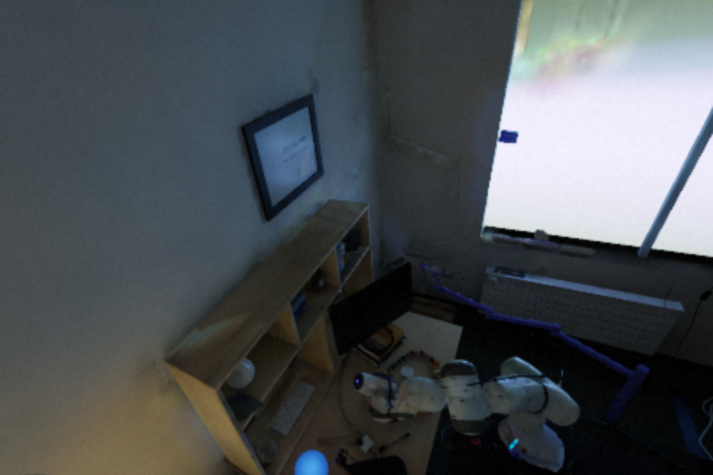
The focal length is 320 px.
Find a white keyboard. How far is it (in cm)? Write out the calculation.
Pixel: (282, 419)
Edge pixels: (278, 431), (308, 384)
Size in the image = √((308 − 278)² + (431 − 384)²) = 56 px
True size ≈ 26.9 cm
Depth = focal length × true size / size in the image = 320 × 26.9 / 56 = 153.7 cm
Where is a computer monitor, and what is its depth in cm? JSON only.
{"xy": [388, 301], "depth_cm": 174.1}
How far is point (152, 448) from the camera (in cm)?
113.3
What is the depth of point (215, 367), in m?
1.015
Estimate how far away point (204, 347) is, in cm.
109.1
